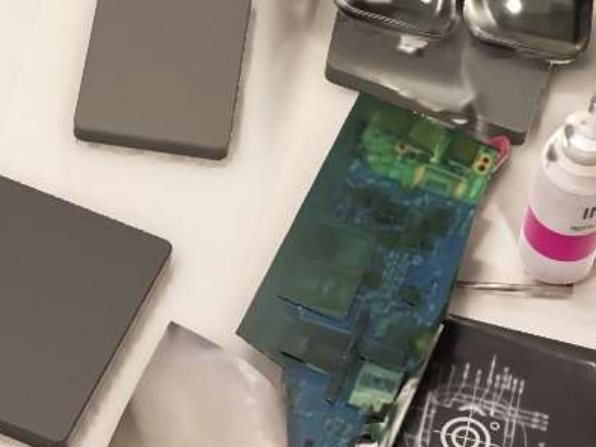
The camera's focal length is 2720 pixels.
Please report the distance between the lens and the glasses at (x=531, y=0). 1.5 m.
Distance of the grey hard drive at (x=136, y=44) from the lens? 1.4 m.
How far into the scene is pixel (x=9, y=429), counting from the camera? 1.3 m.
